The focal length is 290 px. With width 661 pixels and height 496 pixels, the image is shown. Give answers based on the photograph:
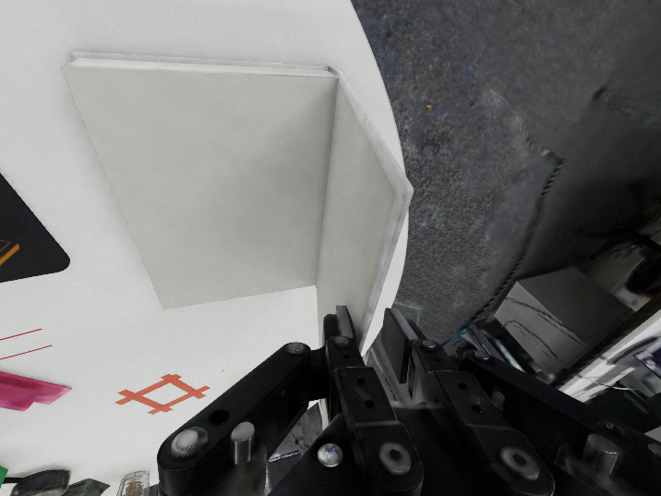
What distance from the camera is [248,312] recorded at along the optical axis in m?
0.410

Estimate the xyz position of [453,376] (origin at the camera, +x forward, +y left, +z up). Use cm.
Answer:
(9.0, -3.8, -4.0)

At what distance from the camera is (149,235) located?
250 millimetres

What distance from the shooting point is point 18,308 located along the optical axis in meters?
0.292

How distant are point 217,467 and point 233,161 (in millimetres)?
215

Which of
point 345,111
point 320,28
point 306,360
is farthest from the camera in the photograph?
point 320,28

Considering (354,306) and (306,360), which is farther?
(354,306)

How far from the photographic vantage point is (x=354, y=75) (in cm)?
25.6

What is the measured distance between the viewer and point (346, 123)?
17.5 centimetres

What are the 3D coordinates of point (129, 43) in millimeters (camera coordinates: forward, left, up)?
(196, 140, 142)

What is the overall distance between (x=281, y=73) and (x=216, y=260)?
182 mm

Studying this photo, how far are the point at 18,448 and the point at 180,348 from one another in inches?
13.35

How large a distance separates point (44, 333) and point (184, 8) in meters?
0.377

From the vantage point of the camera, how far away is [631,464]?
73mm

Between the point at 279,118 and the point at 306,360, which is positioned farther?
the point at 279,118

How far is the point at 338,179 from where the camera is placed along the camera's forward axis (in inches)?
7.95

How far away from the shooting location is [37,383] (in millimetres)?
364
